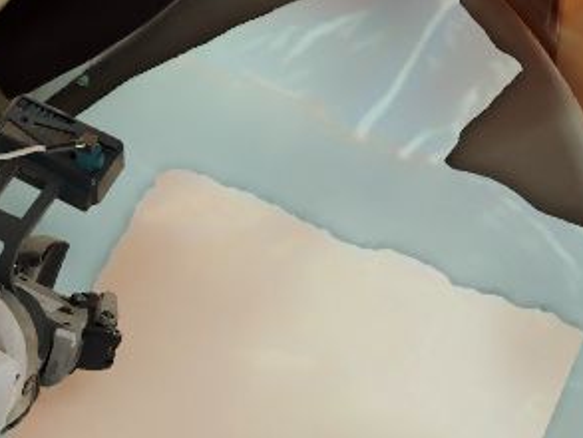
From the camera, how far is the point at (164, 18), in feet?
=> 4.5
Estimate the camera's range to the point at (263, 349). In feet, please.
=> 4.2
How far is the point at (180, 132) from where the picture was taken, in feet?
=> 4.4
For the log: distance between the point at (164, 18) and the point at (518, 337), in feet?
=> 1.0
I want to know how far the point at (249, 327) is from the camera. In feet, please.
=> 4.2
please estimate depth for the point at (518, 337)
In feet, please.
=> 4.2
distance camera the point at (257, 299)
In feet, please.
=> 4.2
